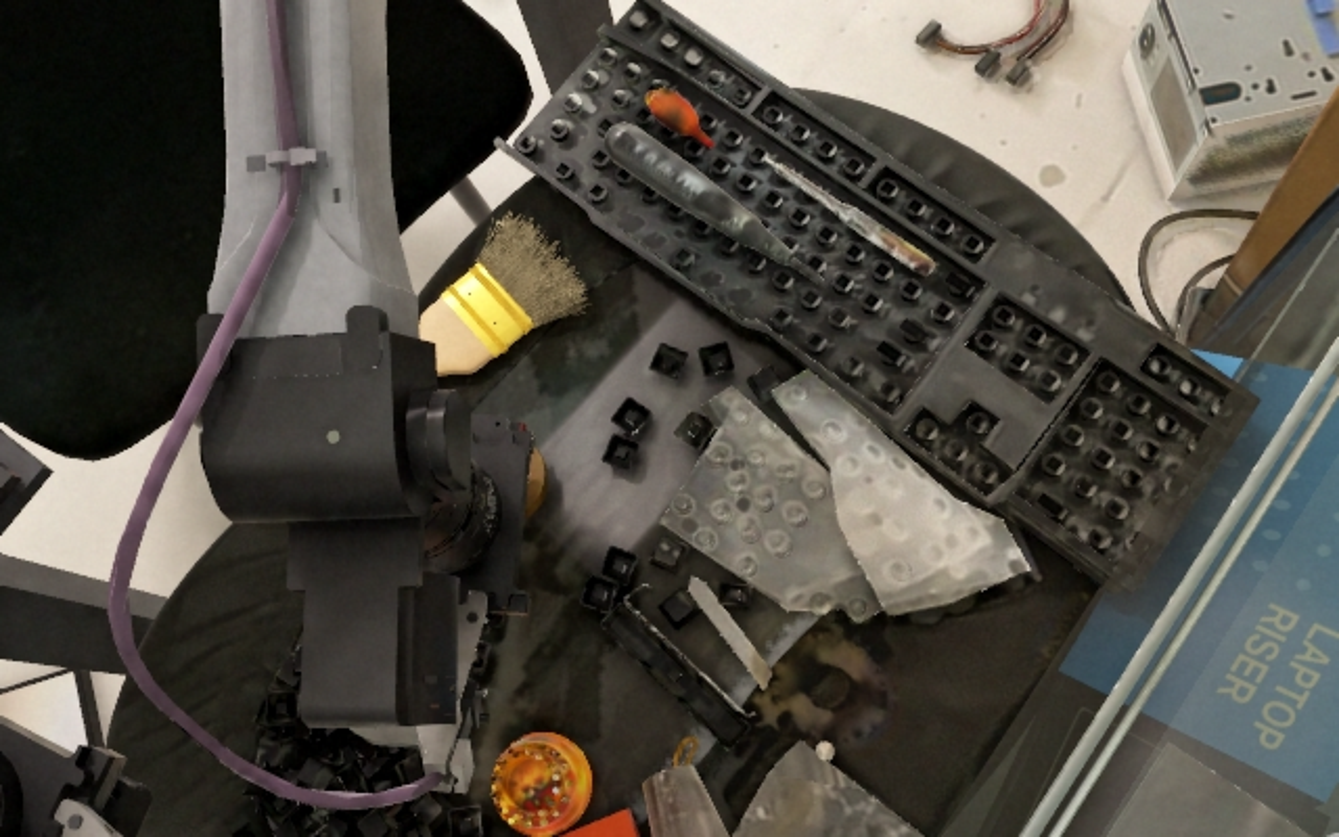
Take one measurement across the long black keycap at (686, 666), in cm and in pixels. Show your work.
Actual size ≈ 9.5 cm
Edge pixels: (622, 602), (749, 730)
Apparent size = sqrt((749 - 622)^2 + (730 - 602)^2) = 180 px
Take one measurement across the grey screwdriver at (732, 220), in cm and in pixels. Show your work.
Actual size ≈ 15.2 cm
Edge pixels: (608, 132), (821, 283)
Apparent size = sqrt((821 - 608)^2 + (283 - 132)^2) = 261 px
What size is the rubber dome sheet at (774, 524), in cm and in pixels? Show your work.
Actual size ≈ 12.8 cm
Edge pixels: (700, 458), (876, 614)
Apparent size = sqrt((876 - 700)^2 + (614 - 458)^2) = 235 px
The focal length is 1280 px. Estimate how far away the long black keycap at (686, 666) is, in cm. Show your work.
Distance from the camera = focal length * actual size / apparent size = 1280 * 9.5 / 180 = 67.6 cm
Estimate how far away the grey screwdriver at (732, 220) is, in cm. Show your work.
Distance from the camera = focal length * actual size / apparent size = 1280 * 15.2 / 261 = 74.5 cm
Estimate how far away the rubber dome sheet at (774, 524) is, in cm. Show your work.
Distance from the camera = focal length * actual size / apparent size = 1280 * 12.8 / 235 = 69.7 cm
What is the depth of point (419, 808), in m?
0.675
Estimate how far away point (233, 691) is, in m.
0.710
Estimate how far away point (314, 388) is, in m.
0.425
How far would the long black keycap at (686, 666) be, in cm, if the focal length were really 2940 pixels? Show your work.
Distance from the camera = focal length * actual size / apparent size = 2940 * 9.5 / 180 = 155.2 cm
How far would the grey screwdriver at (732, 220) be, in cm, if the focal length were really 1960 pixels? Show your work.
Distance from the camera = focal length * actual size / apparent size = 1960 * 15.2 / 261 = 114.1 cm
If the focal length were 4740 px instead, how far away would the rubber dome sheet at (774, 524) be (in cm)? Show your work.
Distance from the camera = focal length * actual size / apparent size = 4740 * 12.8 / 235 = 258.2 cm
